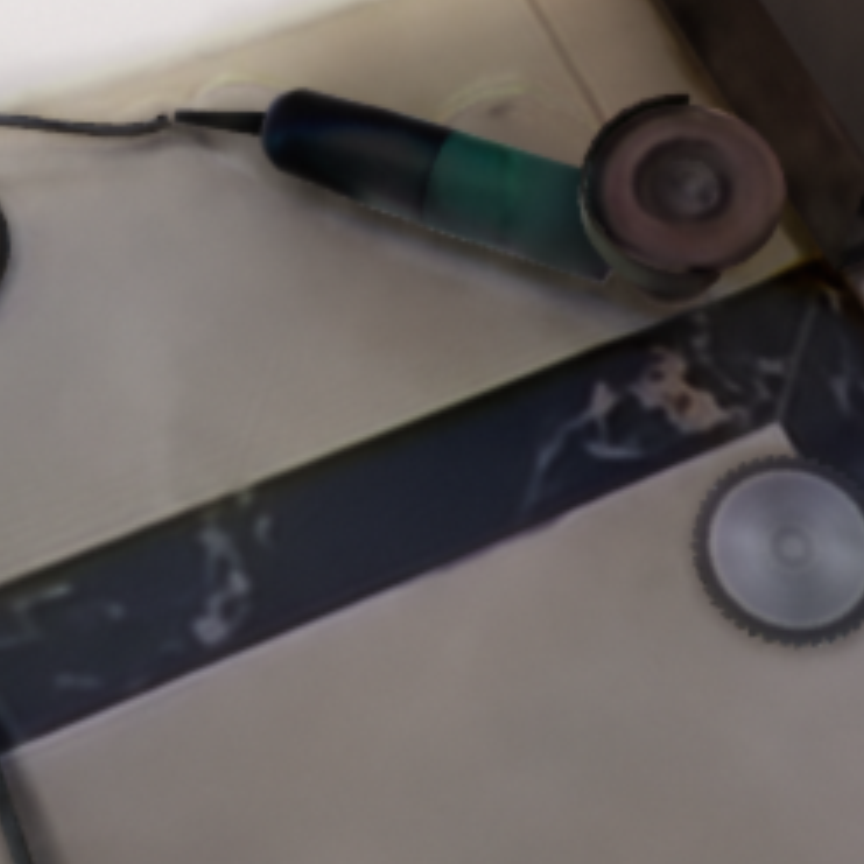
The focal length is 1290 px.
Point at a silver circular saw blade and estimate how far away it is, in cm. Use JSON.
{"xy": [816, 554], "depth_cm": 69.5}
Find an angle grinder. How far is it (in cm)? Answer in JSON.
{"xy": [704, 190], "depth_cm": 67.6}
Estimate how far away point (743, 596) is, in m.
0.683
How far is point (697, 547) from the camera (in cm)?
69.4
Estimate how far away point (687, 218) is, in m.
0.676
